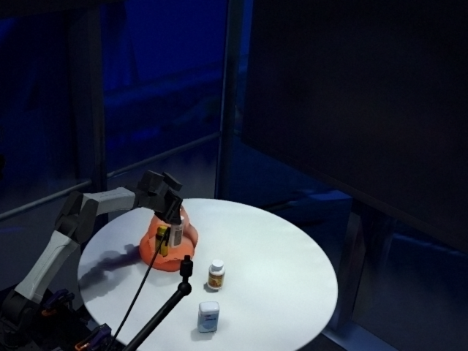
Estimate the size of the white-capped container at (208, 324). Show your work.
True size ≈ 10.0 cm
Edge pixels: (207, 332), (209, 301)
Size in the image = sqrt((209 - 207)^2 + (332 - 301)^2) = 31 px
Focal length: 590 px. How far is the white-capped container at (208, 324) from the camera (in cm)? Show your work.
Distance = focal length * true size / size in the image = 590 * 10.0 / 31 = 190.3 cm
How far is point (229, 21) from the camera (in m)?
3.01
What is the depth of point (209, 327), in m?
1.79
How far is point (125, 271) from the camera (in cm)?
201.3
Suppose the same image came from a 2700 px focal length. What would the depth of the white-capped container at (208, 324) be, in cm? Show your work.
Distance = focal length * true size / size in the image = 2700 * 10.0 / 31 = 871.0 cm
